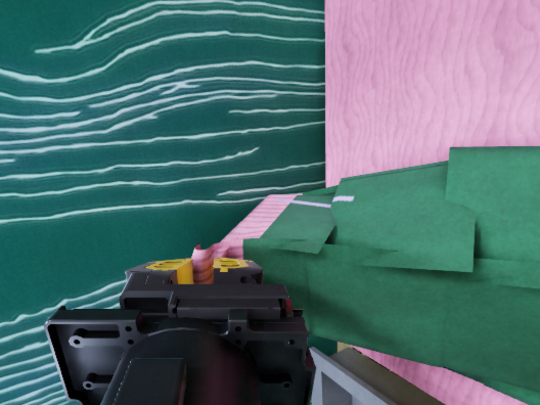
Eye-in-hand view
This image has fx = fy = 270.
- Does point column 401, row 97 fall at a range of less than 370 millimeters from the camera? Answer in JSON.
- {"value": true}
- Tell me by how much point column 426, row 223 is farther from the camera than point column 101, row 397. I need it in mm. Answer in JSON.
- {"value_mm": 83}
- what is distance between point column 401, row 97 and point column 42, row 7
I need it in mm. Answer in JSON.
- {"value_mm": 280}
